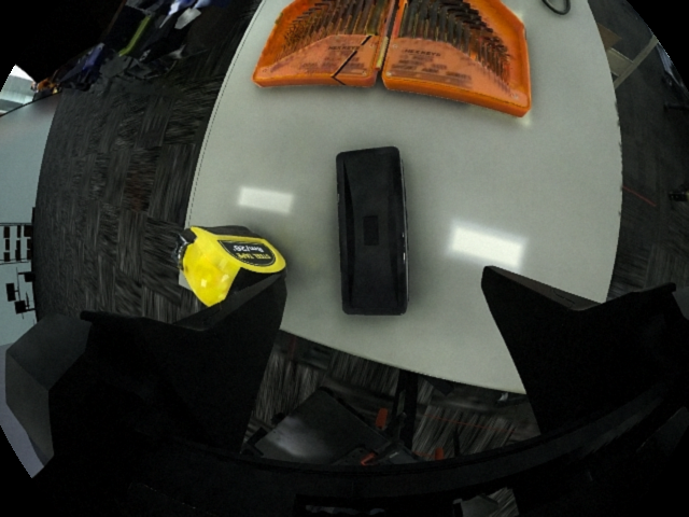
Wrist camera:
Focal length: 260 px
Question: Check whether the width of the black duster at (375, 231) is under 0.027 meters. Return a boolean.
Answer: false

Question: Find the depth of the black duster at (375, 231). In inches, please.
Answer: 7 inches

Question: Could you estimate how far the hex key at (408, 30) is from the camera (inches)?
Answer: 7 inches

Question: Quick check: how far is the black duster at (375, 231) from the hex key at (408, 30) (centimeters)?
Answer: 20 centimeters

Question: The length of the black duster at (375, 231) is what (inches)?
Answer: 5 inches

